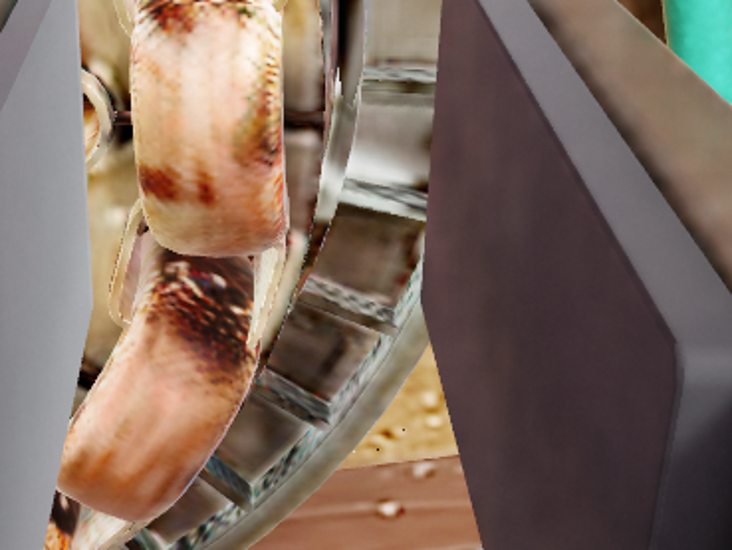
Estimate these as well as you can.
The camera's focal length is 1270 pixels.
Input: Say the move that gets the fingers lined up with the copper coil at (x=191, y=18). Answer in millimetres.
Output: 6 millimetres left and 4 millimetres up.
Input: How far should I advance the hand so its fingertips are level with the copper coil at (x=191, y=18)? Answer in millimetres.
Output: 16 millimetres.
